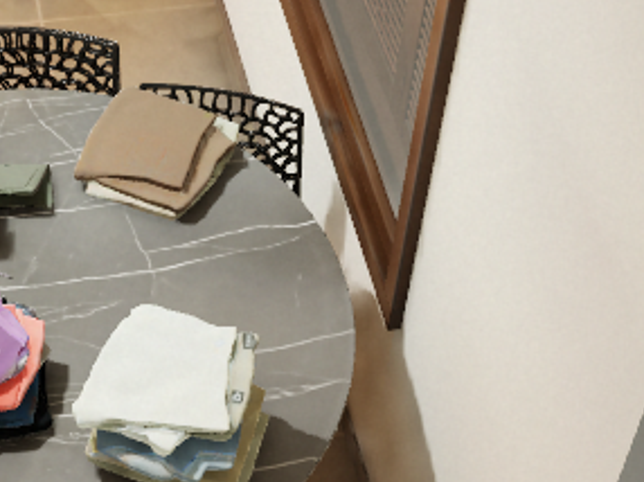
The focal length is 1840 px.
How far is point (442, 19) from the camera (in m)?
3.070
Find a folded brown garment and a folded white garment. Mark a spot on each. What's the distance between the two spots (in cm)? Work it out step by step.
Folded brown garment: at (140, 138), depth ≈ 375.7 cm
Folded white garment: at (133, 393), depth ≈ 322.9 cm
Offset across the image ≈ 49.3 cm
Depth offset = 375.7 - 322.9 = 52.8 cm
Straight-line distance = sqrt(offset across the image^2 + depth offset^2) = sqrt(49.3^2 + 52.8^2) = 72.2 cm
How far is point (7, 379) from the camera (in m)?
3.305
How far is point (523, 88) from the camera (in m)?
2.804
